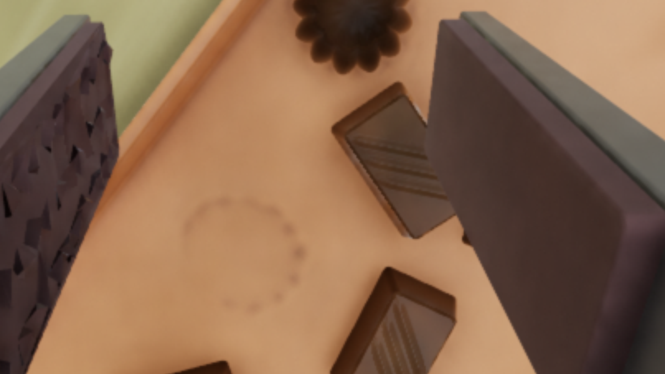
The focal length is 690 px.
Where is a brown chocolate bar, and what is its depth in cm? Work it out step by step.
Location: (398, 368)
Opposite edges: (355, 323), (432, 364)
Size in the image = √((432 - 355)² + (364 - 323)²) = 87 px
True size ≈ 2.4 cm
Distance from the camera = focal length × true size / size in the image = 690 × 2.4 / 87 = 19.0 cm
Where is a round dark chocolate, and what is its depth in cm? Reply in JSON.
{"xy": [372, 9], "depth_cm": 15.7}
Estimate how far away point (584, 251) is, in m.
0.050
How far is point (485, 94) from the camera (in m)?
0.072
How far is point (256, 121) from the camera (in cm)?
18.4
